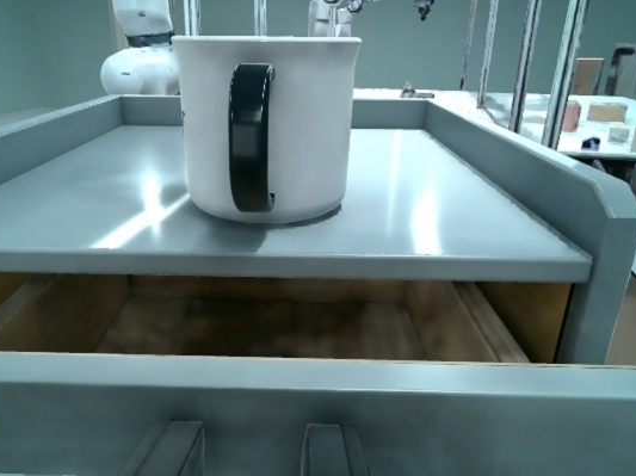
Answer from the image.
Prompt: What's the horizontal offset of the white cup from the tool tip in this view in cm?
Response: Roughly 0.5 cm to the left for the white cup.

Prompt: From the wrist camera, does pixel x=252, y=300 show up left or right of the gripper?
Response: Confirmed: left.

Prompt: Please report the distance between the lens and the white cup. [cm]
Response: I'd say 19.6 cm.

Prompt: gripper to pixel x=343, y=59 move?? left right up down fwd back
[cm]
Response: 3.5 cm to the right, 15.0 cm up and 7.4 cm forward from the fingertips.

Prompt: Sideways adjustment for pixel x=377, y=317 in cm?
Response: 8.5 cm to the right to line up with pixel x=377, y=317.

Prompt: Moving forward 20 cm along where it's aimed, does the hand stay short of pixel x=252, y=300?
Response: Yep

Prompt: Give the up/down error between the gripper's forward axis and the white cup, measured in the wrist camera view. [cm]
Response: Approximately 10.8 cm up.

